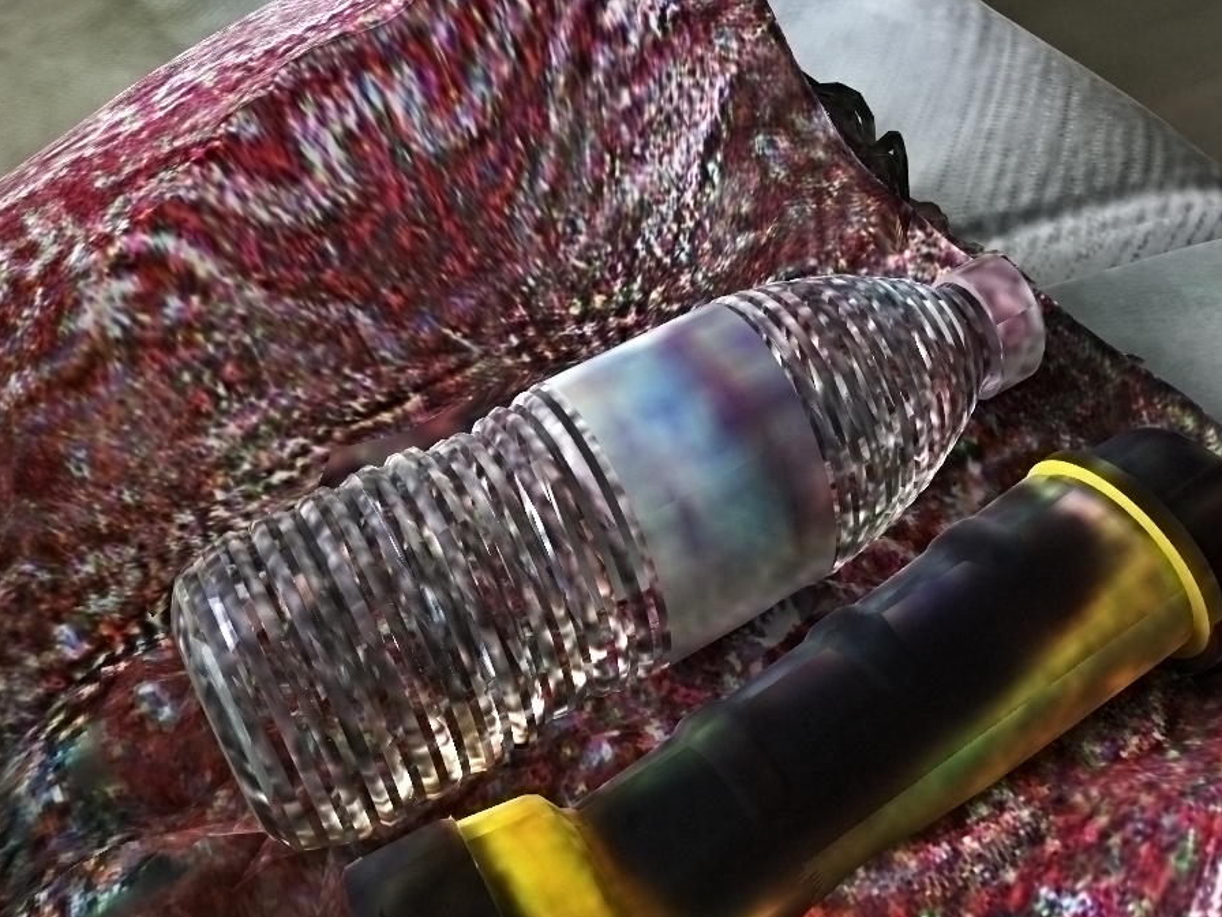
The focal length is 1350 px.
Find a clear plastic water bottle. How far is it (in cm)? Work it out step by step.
Location: (593, 464)
Edge pixels: (210, 725), (1000, 349)
Size in pixels = sqrt((1000 - 210)**2 + (725 - 349)**2) = 875 px
Actual size ~ 17.8 cm
Distance from the camera = focal length * actual size / size in pixels = 1350 * 17.8 / 875 = 27.5 cm
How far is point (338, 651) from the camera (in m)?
0.240
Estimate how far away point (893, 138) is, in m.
0.386
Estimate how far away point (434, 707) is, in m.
0.247
